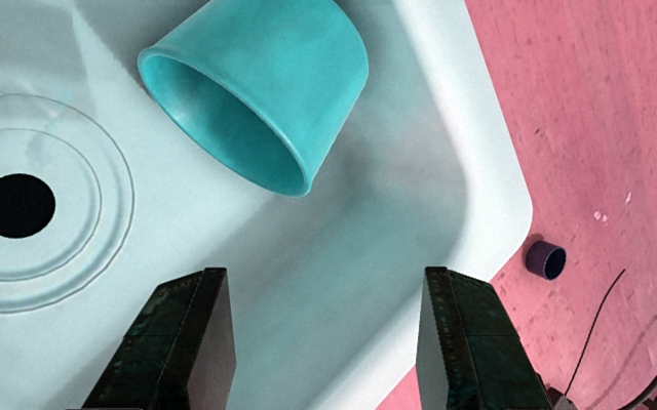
Work out where to send the fingers, relative to themselves, to reach the teal cup.

Left by 1.8 centimeters / up by 4.0 centimeters / forward by 4.3 centimeters

L/R offset to the small dark purple cap from the tips?

Right by 14.2 centimeters

how far in front of the tool tip is the small dark purple cap, along the approach

20.3 centimeters

